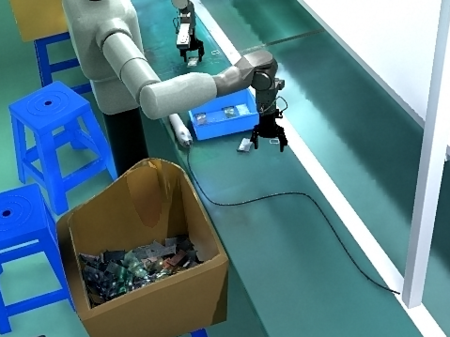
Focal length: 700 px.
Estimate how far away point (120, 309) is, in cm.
191.1
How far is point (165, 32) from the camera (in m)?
2.914
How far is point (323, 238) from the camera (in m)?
1.950
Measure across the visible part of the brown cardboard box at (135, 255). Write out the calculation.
True span ≈ 45.4 cm
Opposite edges: (65, 279), (214, 229)
Apparent span = √((214 − 65)² + (279 − 229)²) = 157 px
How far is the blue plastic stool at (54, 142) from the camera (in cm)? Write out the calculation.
True span ≈ 46.8 cm
Opposite edges: (30, 94), (76, 185)
Apparent span = √((76 − 30)² + (185 − 94)²) = 102 px
Distance = focal length × true span / apparent span = 700 × 46.8 / 102 = 321.2 cm
